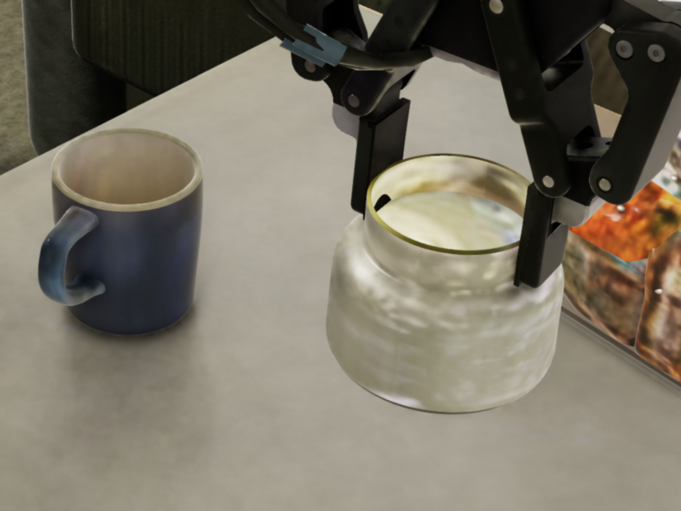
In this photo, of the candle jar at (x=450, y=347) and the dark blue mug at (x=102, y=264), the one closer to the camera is the candle jar.
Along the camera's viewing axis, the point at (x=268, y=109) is 32.9 inches out.
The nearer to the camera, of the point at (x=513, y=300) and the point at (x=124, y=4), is the point at (x=513, y=300).
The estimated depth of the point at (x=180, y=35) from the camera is 45.8 inches.
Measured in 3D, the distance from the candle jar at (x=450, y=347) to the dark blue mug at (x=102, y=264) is 7.0 inches.
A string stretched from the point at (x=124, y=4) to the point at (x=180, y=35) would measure 2.2 inches.
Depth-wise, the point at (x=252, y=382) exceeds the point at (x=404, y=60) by 5.9 inches.
